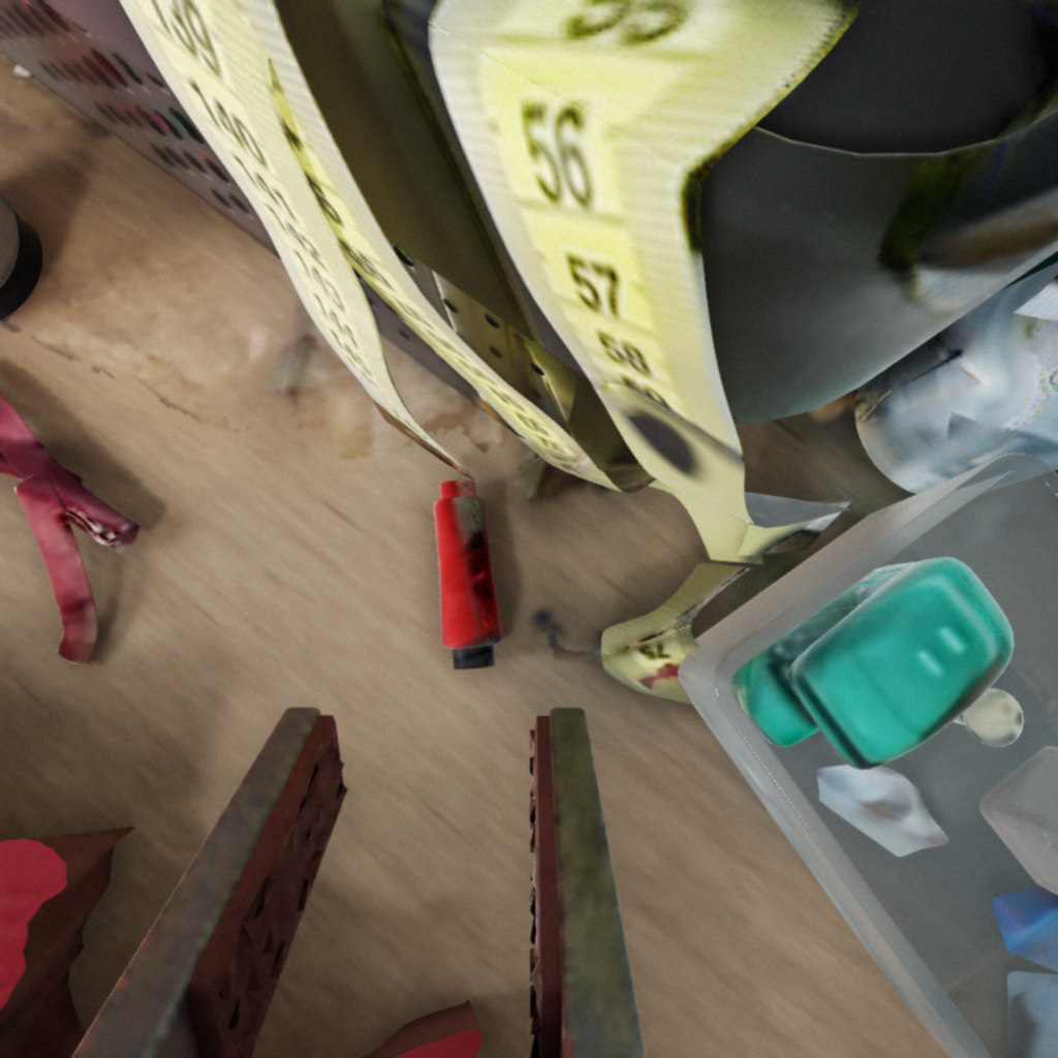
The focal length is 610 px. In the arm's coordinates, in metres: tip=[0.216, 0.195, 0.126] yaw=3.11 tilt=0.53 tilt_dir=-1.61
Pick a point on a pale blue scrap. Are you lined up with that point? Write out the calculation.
Pale blue scrap: at (877, 801)
Going straight down, the gripper lands at: (476, 694)
Gap right in the image ≈ 0.110 m
Gap up in the image ≈ -0.028 m
Image right, in the arm's axes = (cos(yaw), sin(yaw)) = (cos(3.11), sin(3.11)) = (-1.000, 0.032)
Image up, in the arm's axes = (-sin(yaw), cos(yaw)) = (-0.032, -1.000)
Move = gap right × image right + gap up × image up = 0.110 × (-1.000, 0.032) + (-0.028) × (-0.032, -1.000) = (-0.109, 0.032) m
New position = tip + move = (0.216, 0.195) + (-0.109, 0.032) = (0.107, 0.227) m
Length of the move = √((-0.109)² + 0.032²) = 0.114 m
Lined up (within 0.02 m)? 0.114 ≥ 0.02, so no
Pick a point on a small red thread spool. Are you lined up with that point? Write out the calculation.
Small red thread spool: at (462, 557)
Going straight down, the gripper lands at: (476, 694)
Gap right in the image ≈ -0.002 m
Gap up in the image ≈ 0.038 m
Image right, in the arm's axes = (cos(yaw), sin(yaw)) = (cos(3.11), sin(3.11)) = (-1.000, 0.032)
Image up, in the arm's axes = (-sin(yaw), cos(yaw)) = (-0.032, -1.000)
Move = gap right × image right + gap up × image up = -0.002 × (-1.000, 0.032) + 0.038 × (-0.032, -1.000) = (0.001, -0.038) m
New position = tip + move = (0.216, 0.195) + (0.001, -0.038) = (0.217, 0.157) m
Length of the move = √(0.001² + (-0.038)²) = 0.038 m
Lined up (within 0.02 m)? 0.038 ≥ 0.02, so no
